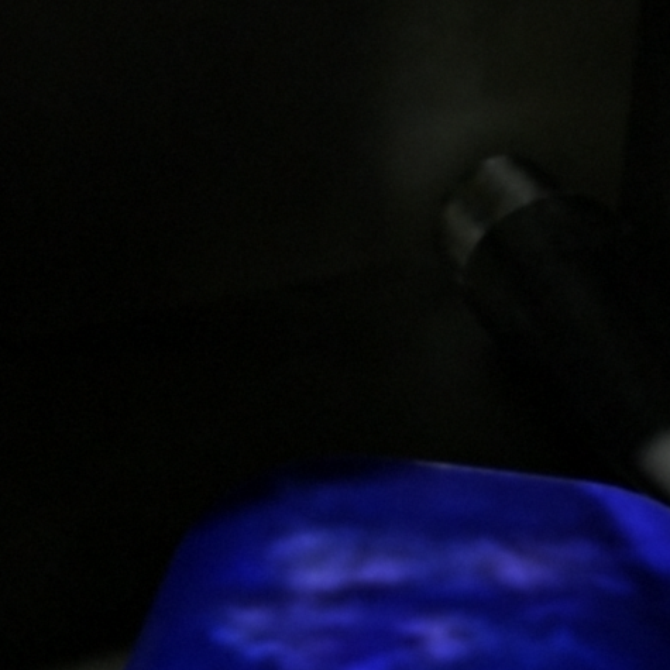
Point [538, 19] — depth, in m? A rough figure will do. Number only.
0.27
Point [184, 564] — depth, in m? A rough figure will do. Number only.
0.17
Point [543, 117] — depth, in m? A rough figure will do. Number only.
0.29
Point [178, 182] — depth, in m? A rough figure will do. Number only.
0.26
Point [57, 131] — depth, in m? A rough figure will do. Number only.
0.25
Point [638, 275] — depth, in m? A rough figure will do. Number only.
0.23
